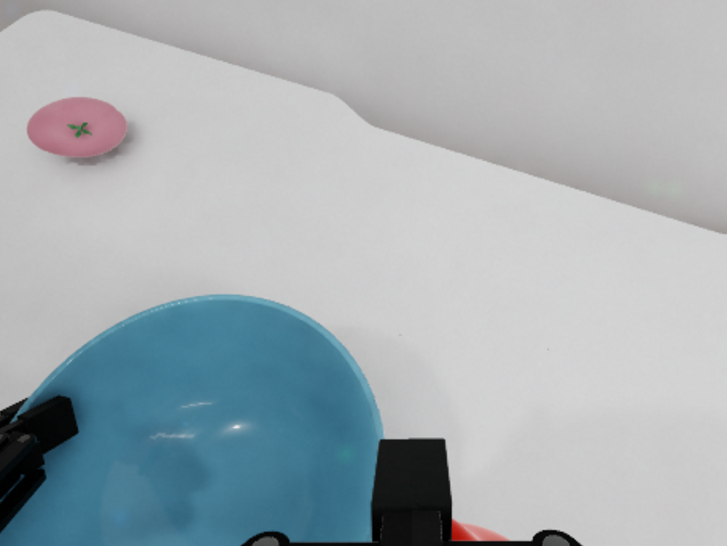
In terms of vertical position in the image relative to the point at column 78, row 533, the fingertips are further up.
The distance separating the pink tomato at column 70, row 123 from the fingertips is 17 inches.
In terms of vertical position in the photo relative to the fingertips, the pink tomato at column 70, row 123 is further up.
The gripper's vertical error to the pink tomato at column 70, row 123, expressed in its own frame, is 3 inches up.
